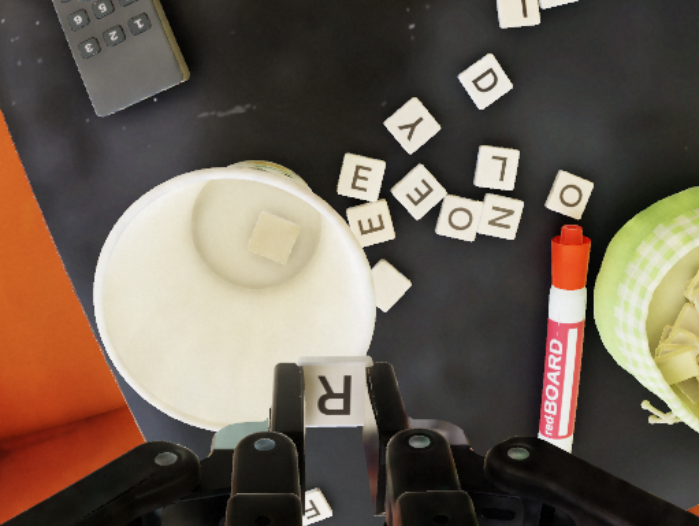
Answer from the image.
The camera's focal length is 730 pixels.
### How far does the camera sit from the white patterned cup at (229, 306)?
312 mm

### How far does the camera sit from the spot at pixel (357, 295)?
239 mm

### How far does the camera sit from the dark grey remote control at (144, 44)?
279 mm

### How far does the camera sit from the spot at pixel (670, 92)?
321 mm

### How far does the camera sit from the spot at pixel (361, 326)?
231 mm

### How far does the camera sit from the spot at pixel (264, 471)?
127 mm

